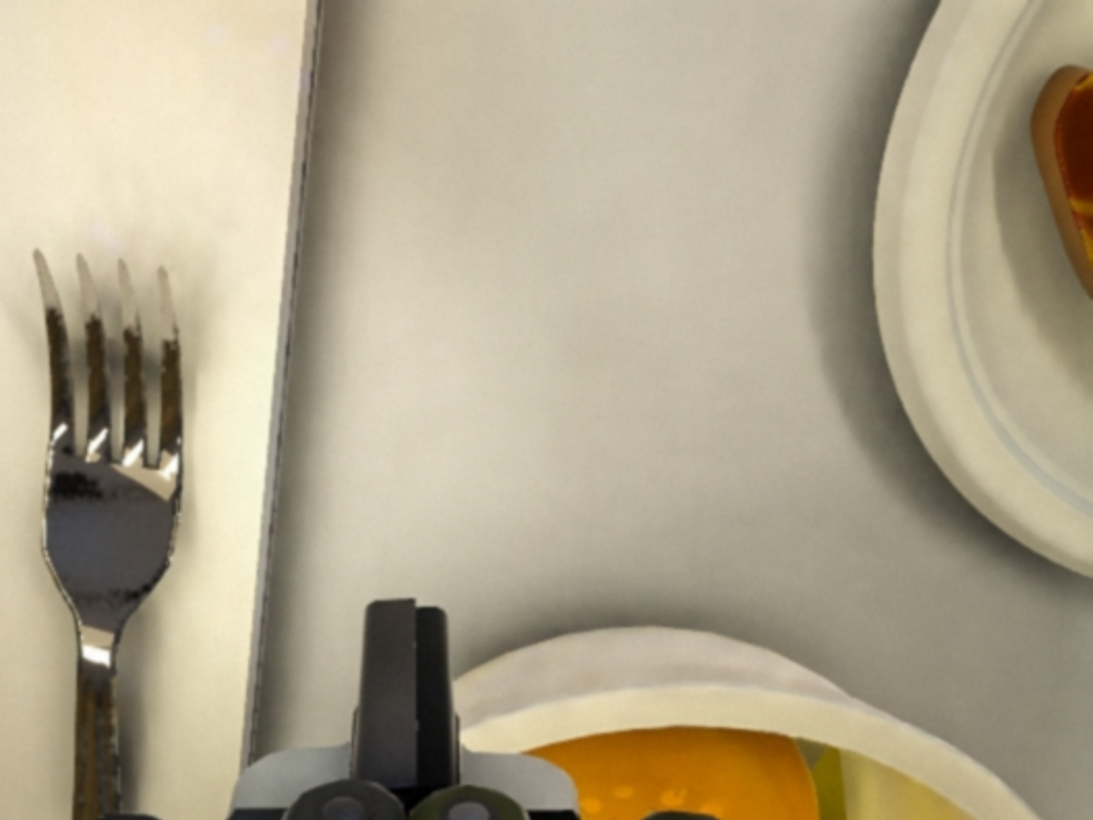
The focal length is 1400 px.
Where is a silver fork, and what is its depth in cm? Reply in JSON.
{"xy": [119, 508], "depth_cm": 23.7}
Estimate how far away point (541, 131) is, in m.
0.23
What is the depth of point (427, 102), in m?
0.23
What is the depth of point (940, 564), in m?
0.27
